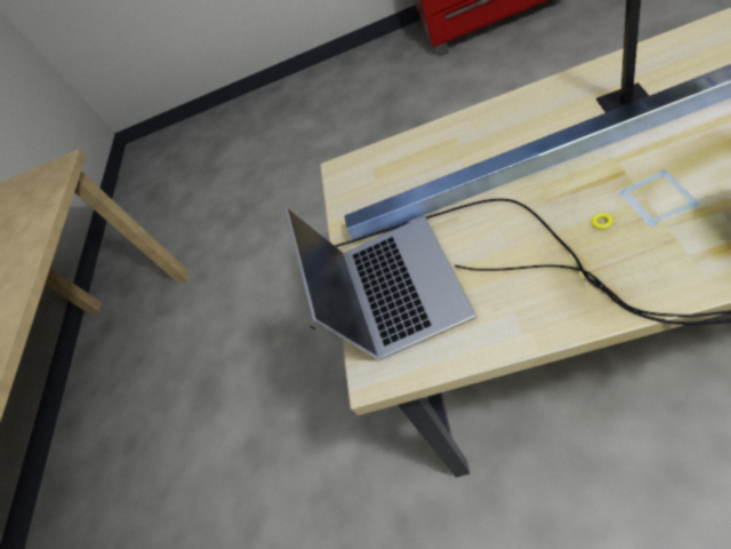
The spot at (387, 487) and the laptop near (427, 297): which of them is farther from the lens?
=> the spot at (387, 487)
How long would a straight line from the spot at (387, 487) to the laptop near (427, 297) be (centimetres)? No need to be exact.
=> roughly 90 cm
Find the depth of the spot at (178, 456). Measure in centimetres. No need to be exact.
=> roughly 202 cm
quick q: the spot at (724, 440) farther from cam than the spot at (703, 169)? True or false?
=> true
